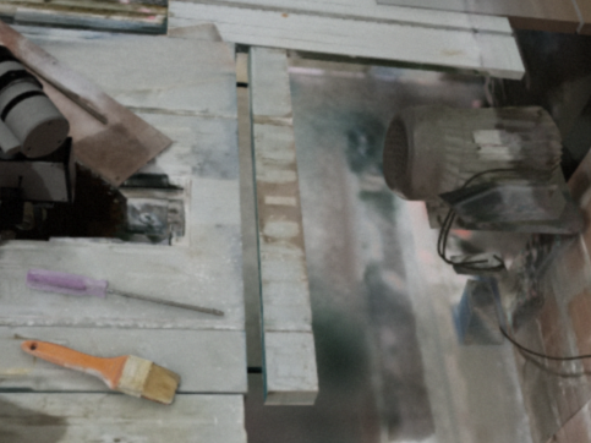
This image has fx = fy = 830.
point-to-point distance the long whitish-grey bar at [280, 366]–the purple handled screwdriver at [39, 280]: 30.6cm
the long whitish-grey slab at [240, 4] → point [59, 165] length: 55.3cm
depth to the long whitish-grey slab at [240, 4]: 140.8cm
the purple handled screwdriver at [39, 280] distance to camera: 99.6cm
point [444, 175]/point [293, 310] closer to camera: Point [293, 310]
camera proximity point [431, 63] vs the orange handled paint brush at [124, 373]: The orange handled paint brush at [124, 373]
